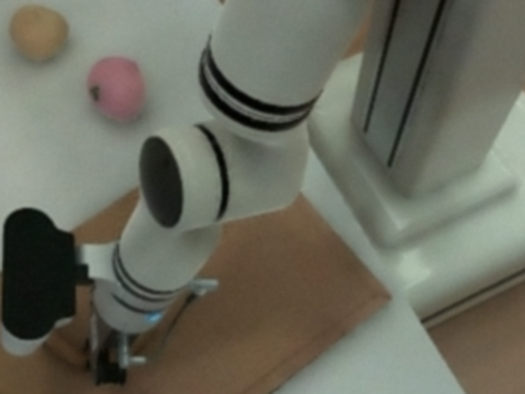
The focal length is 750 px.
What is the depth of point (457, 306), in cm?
132.9
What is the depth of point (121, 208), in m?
0.77
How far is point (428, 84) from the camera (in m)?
1.01
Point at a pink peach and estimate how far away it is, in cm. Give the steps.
Position in the image: (103, 85)
Opposite edges: (116, 56), (116, 119)
Apparent size = 119 - 56 = 63 px
True size ≈ 6.7 cm
Distance = focal length · true size / apparent size = 750 · 6.7 / 63 = 79.8 cm
